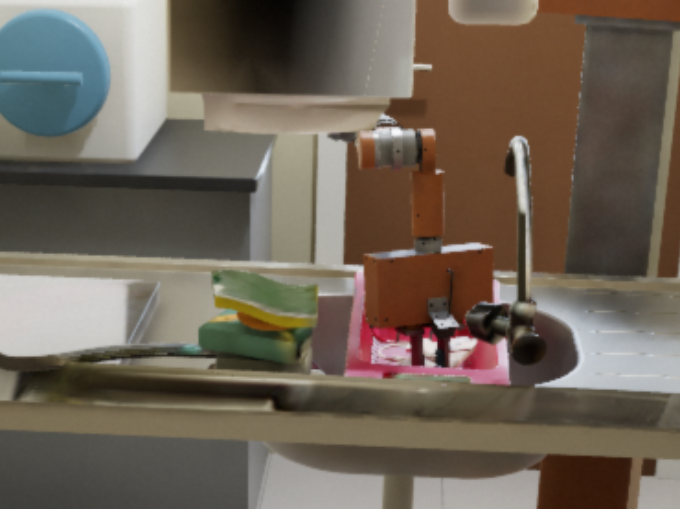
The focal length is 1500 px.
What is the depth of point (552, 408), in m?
1.67
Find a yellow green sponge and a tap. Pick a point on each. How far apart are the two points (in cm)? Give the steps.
Yellow green sponge: pixel (283, 305), depth ≈ 170.0 cm
Tap: pixel (528, 348), depth ≈ 164.2 cm
Gap across the image ≈ 27.0 cm
Depth gap = 170.0 − 164.2 = 5.8 cm
Straight-line distance = √(gap across the image² + depth gap²) = √(27.0² + 5.8²) = 27.6 cm
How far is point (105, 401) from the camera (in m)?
1.72
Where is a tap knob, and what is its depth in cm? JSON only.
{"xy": [482, 326], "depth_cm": 170.6}
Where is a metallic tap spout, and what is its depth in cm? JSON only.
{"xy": [519, 160], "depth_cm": 169.3}
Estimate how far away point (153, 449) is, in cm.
337.1
